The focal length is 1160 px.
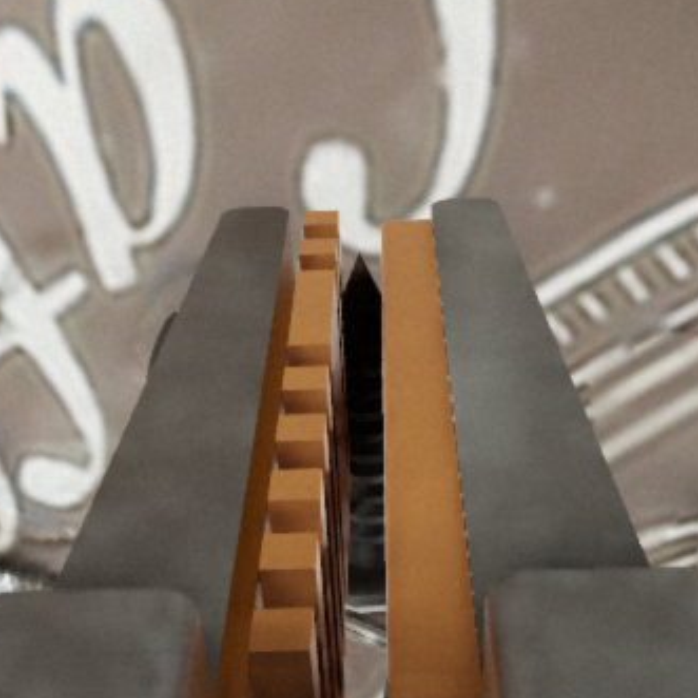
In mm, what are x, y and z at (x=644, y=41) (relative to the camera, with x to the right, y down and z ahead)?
(28, -29, 111)

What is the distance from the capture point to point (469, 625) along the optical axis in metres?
0.04

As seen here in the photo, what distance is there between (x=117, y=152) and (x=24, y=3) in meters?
0.02

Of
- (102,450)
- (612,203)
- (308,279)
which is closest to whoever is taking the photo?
(308,279)

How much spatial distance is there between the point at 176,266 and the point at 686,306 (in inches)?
2.18

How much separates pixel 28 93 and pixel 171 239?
0.02 metres

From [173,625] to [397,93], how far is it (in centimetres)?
9.1

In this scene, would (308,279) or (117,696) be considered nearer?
(117,696)

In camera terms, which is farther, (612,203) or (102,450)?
(102,450)

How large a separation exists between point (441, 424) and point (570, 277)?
0.252 feet

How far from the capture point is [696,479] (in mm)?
133

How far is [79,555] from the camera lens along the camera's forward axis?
0.139 ft

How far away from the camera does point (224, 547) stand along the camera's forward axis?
0.04m

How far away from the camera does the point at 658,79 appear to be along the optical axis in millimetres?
112

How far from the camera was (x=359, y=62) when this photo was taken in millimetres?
116

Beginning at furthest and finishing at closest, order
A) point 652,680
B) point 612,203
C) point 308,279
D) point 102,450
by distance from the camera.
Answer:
point 102,450 → point 612,203 → point 308,279 → point 652,680

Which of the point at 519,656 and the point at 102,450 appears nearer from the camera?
the point at 519,656

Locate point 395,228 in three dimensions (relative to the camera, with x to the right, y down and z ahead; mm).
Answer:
(3, -7, 68)

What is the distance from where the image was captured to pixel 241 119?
0.394 ft

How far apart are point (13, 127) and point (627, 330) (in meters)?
0.07

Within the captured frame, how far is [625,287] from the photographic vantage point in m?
0.12

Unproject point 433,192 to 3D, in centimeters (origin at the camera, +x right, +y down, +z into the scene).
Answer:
(0.9, -1.6, 12.1)

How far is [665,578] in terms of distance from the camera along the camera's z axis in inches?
1.29
